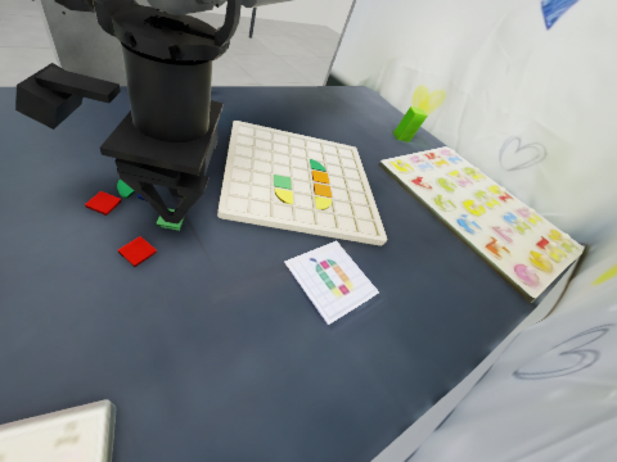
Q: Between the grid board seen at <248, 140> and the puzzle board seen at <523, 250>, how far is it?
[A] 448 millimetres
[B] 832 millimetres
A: A
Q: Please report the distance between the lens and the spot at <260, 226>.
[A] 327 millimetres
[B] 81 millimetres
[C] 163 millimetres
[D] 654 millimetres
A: A
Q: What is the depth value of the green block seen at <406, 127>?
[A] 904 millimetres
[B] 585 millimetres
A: B
